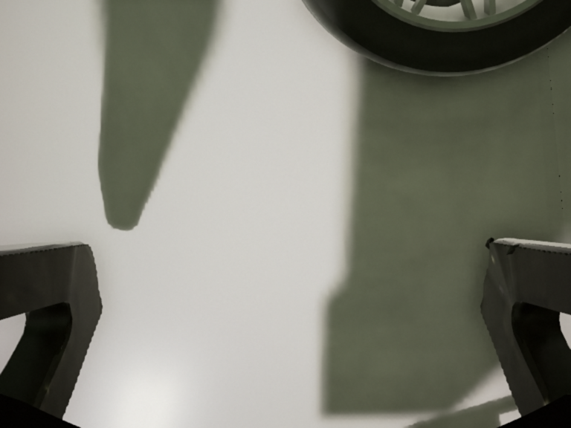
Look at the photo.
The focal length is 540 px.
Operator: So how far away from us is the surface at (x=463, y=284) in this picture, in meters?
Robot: 0.110
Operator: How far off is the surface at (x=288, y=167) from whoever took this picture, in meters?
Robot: 0.101
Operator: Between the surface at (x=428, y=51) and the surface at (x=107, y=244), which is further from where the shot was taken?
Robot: surface at (x=107, y=244)
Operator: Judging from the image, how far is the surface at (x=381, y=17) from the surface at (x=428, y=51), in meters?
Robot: 0.008
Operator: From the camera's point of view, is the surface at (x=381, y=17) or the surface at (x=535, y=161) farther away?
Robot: surface at (x=535, y=161)
